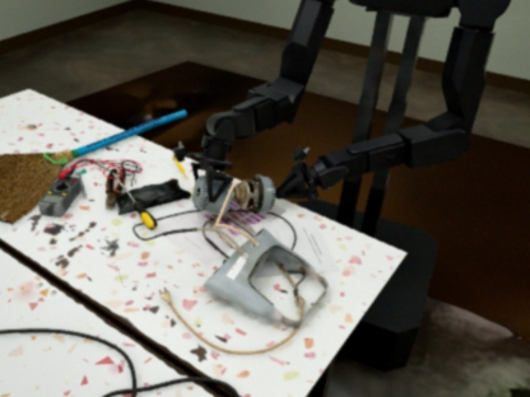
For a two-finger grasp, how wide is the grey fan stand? 0.20 m
